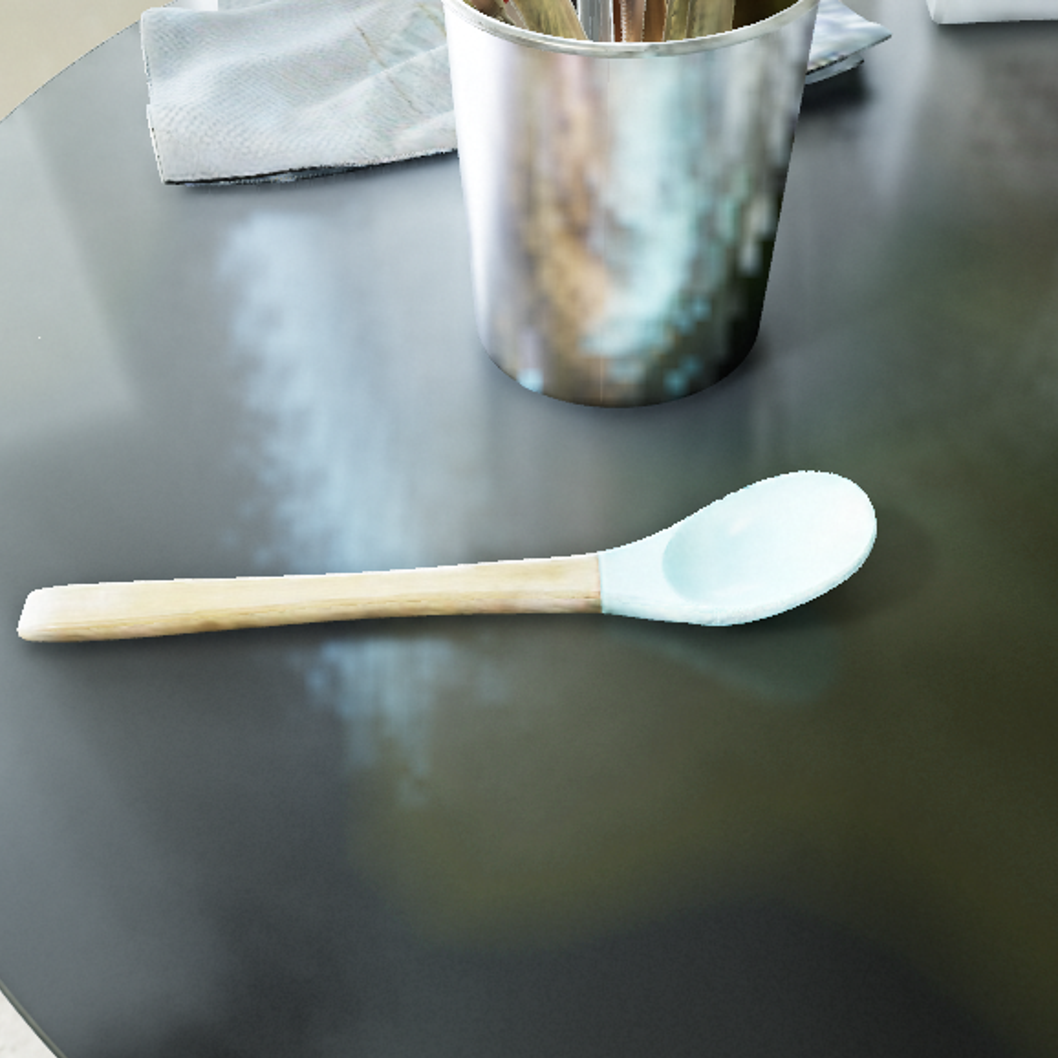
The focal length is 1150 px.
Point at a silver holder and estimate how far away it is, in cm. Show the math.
Position in the image: (661, 235)
Opposite edges: (463, 204), (781, 204)
Apparent span = 781 − 463 = 318 px
Actual span ≈ 12.6 cm
Distance = focal length × actual span ÷ apparent span = 1150 × 12.6 ÷ 318 = 45.6 cm
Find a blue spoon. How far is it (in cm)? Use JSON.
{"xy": [777, 548], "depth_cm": 41.6}
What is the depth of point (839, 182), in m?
0.604
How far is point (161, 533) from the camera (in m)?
0.457
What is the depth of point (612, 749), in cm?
38.3
